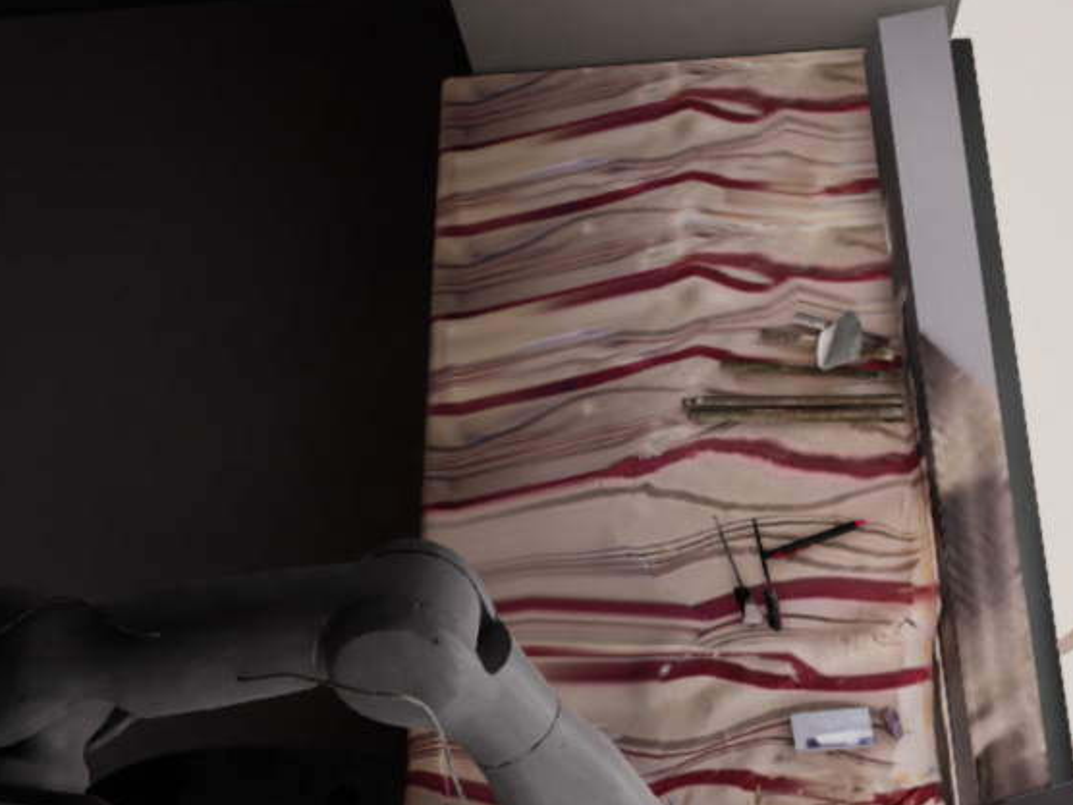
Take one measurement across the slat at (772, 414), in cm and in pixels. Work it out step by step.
Real size ≈ 26.1 cm
Opposite edges: (700, 416), (904, 412)
Size in pixels = √((904 - 700)² + (416 - 412)²) = 204 px
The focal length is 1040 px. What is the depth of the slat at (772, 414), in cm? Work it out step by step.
Depth = focal length · real size / size in pixels = 1040 · 26.1 / 204 = 133.1 cm
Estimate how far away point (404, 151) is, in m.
2.43
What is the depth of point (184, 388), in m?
2.28
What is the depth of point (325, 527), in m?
2.15
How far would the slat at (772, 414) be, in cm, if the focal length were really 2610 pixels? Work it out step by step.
Depth = focal length · real size / size in pixels = 2610 · 26.1 / 204 = 333.9 cm
